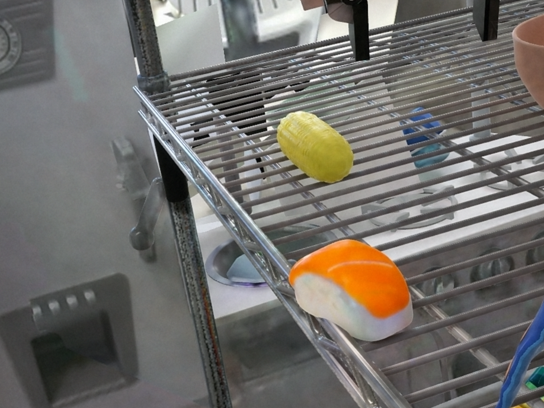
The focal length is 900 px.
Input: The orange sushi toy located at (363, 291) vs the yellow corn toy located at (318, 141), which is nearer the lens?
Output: the orange sushi toy
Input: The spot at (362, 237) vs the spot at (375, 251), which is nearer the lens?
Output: the spot at (375, 251)
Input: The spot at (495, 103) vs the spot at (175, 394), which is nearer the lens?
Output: the spot at (495, 103)
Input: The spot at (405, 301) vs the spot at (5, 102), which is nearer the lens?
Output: the spot at (405, 301)
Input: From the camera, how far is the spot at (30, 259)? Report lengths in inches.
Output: 35 inches
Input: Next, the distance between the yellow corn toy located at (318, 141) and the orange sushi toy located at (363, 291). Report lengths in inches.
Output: 7 inches
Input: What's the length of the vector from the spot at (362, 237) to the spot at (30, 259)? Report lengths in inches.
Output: 20 inches
